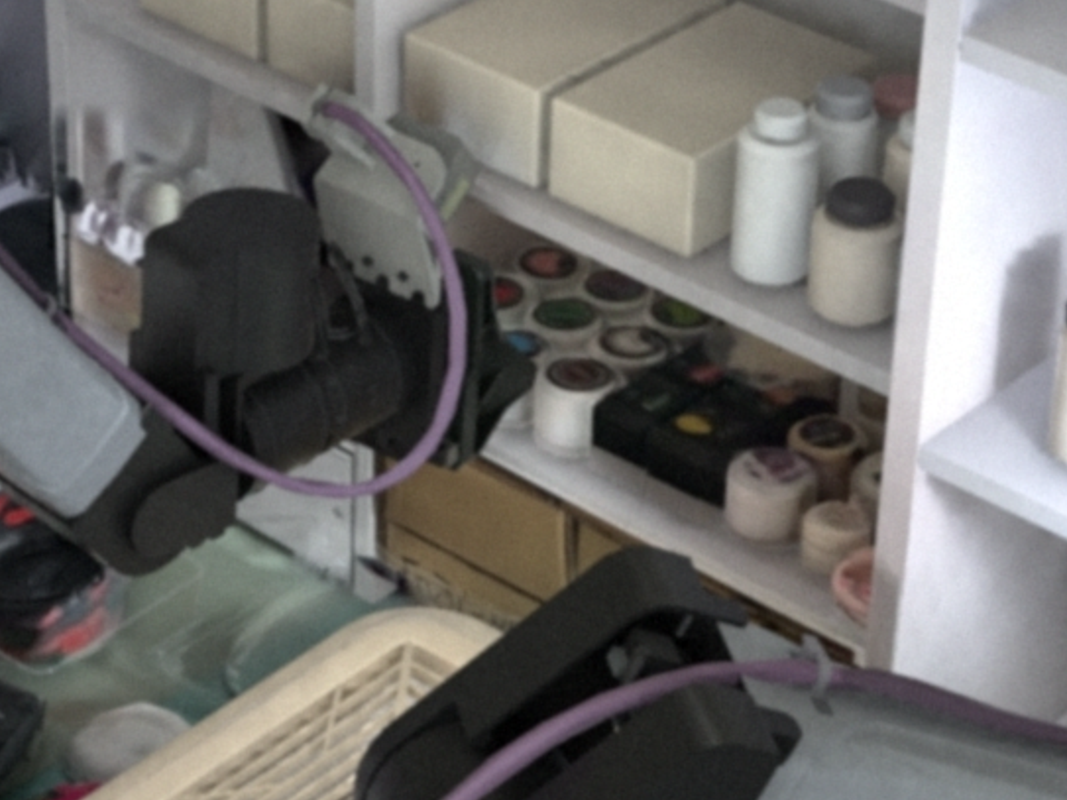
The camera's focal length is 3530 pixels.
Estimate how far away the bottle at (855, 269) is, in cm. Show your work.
Actual size ≈ 6.2 cm
Opposite edges: (851, 325), (862, 176)
Apparent size = √((862 − 851)² + (325 − 176)²) = 149 px
Distance = focal length × actual size ÷ apparent size = 3530 × 6.2 ÷ 149 = 146.9 cm
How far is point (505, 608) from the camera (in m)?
1.707
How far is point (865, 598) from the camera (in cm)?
154.0
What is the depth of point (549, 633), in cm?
98.5
